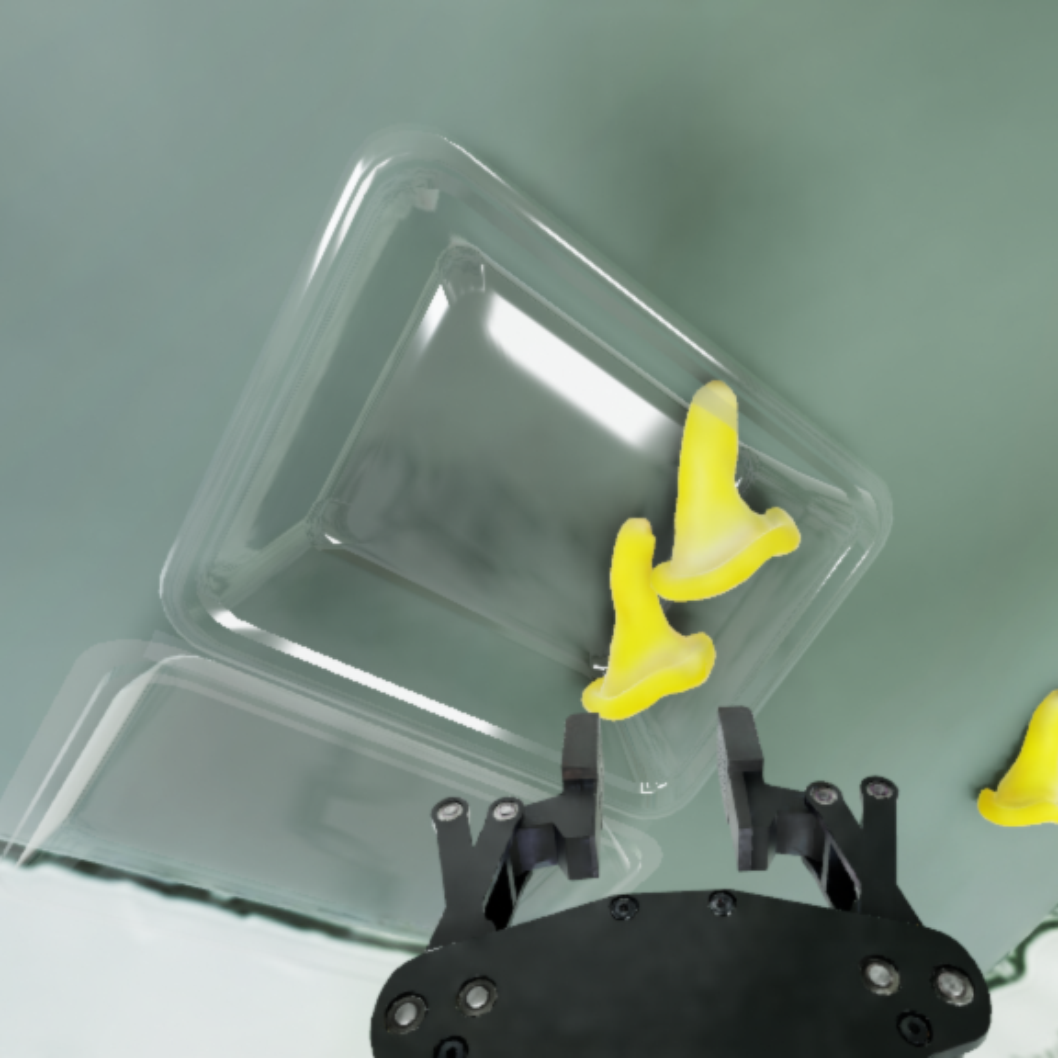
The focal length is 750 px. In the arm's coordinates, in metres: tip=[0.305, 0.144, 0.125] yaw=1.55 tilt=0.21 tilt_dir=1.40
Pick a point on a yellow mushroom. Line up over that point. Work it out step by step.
Yellow mushroom: at (704, 564)
Spot straight below the gripper: (599, 590)
Gap right in the picture ≈ 0.029 m
Gap up in the picture ≈ 0.016 m
Picture right, in the arm's axes = (cos(yaw), sin(yaw)) = (cos(1.55), sin(1.55)) = (0.021, 1.000)
Picture up, in the arm's axes = (-sin(yaw), cos(yaw)) = (-1.000, 0.021)
Move = gap right × picture right + gap up × picture up = 0.029 × (0.021, 1.000) + 0.016 × (-1.000, 0.021) = (-0.015, 0.029) m
New position = tip + move = (0.305, 0.144) + (-0.015, 0.029) = (0.290, 0.173) m
Distance to move = √((-0.015)² + 0.029²) = 0.033 m
Lined up already (within 0.02 m)? 0.033 ≥ 0.02, so no
